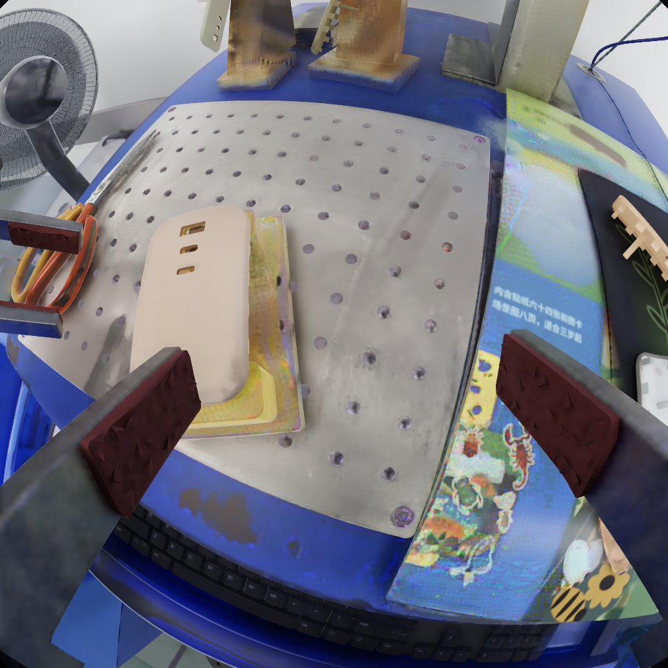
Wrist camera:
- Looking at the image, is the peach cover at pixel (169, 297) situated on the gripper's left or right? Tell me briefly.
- Looks like left.
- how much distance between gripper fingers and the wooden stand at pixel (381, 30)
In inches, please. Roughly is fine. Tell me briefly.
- Distance is 13 inches.
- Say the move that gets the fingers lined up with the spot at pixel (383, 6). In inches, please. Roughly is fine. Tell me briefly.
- You'd go 2 inches right and 10 inches up.
